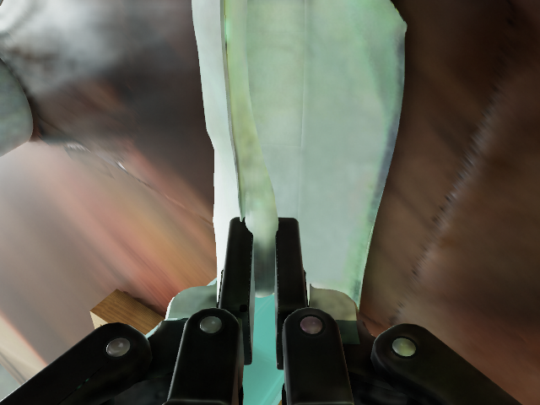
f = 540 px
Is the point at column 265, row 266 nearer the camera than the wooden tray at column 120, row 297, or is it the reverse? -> the point at column 265, row 266
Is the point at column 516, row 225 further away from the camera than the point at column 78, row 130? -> no
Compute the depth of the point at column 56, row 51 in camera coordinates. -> ~276 millimetres
